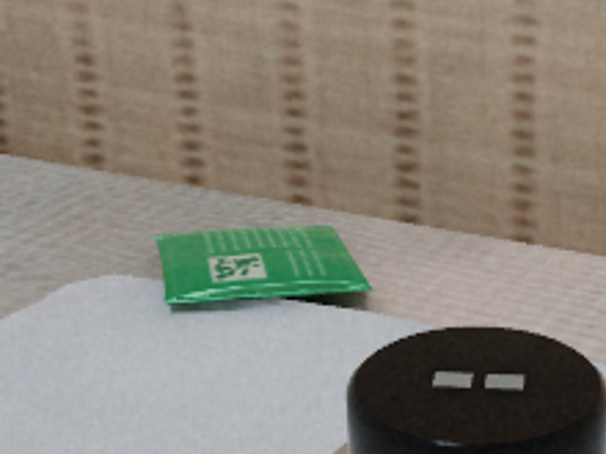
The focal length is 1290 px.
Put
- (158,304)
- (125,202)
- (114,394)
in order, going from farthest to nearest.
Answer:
(125,202) → (158,304) → (114,394)

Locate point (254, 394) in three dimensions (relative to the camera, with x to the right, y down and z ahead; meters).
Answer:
(-0.016, 0.056, 0.439)

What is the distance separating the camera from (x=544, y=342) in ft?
0.946

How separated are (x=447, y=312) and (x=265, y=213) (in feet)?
0.472

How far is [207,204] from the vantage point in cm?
63.7

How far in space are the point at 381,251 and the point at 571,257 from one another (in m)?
0.083

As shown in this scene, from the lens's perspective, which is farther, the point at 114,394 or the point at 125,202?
the point at 125,202

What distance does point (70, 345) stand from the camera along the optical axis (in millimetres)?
482

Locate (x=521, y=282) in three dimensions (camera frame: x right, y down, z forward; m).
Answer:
(0.090, 0.023, 0.529)

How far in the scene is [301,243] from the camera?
549 mm

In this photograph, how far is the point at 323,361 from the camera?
45.9 cm

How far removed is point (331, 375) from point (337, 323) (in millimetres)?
42

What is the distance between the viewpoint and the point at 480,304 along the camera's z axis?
1.676 ft

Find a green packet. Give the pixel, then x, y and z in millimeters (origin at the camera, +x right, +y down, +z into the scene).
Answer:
[207, 273], at (-37, 18, 517)

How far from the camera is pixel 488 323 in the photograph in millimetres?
494

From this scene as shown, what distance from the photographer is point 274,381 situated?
44.7 cm

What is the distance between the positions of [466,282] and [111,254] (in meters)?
0.160
